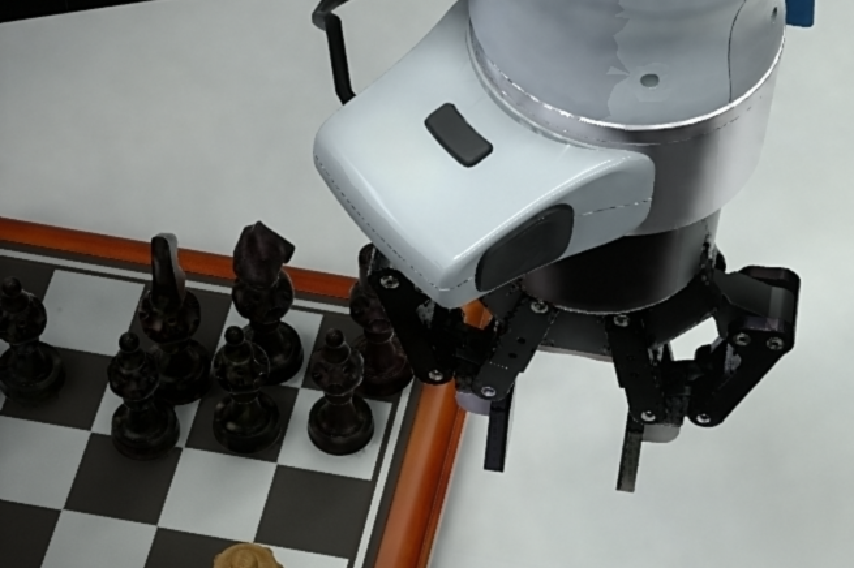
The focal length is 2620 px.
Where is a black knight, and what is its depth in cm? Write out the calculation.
Position in the image: (269, 287)
Edges: (234, 305), (293, 300)
Apparent size = √((293 − 234)² + (305 − 300)²) = 59 px
Physical size ≈ 2.5 cm
Distance = focal length × physical size ÷ apparent size = 2620 × 2.5 ÷ 59 = 111.0 cm
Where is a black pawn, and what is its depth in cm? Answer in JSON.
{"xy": [344, 429], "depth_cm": 107.1}
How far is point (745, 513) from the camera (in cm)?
109.4
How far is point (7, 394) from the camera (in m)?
1.079
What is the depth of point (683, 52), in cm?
68.6
